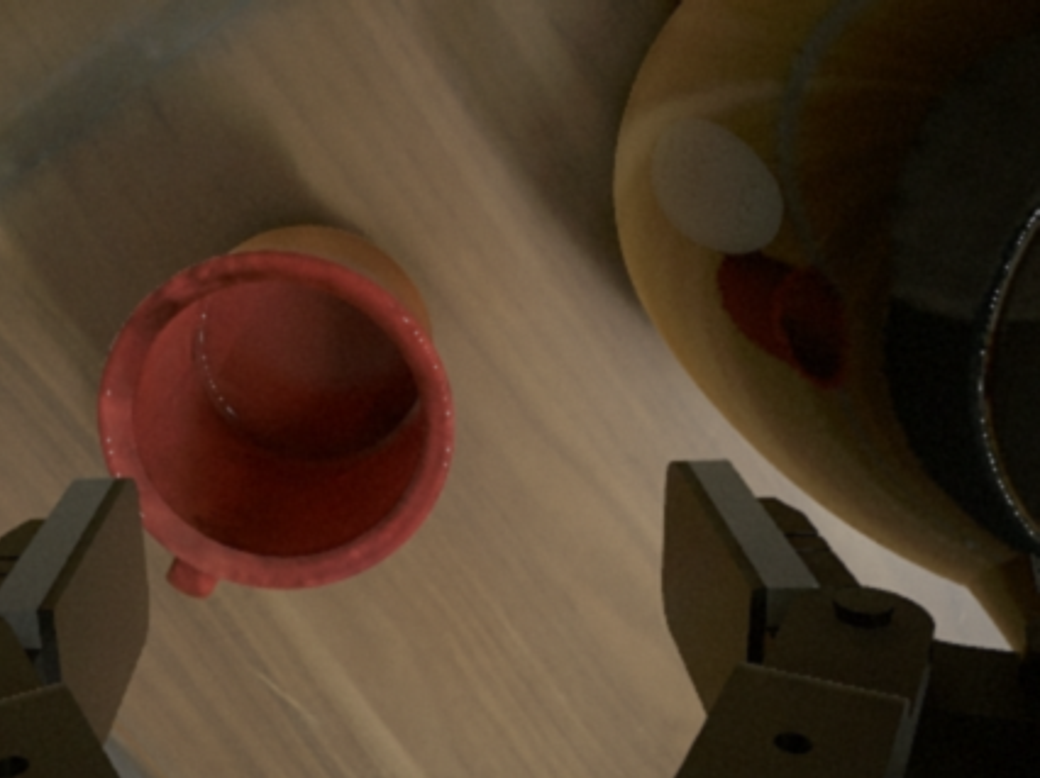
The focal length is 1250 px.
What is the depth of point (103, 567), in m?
0.14
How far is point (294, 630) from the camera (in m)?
0.43
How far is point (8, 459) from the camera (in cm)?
41.6
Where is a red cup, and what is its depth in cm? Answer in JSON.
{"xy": [328, 398], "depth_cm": 40.3}
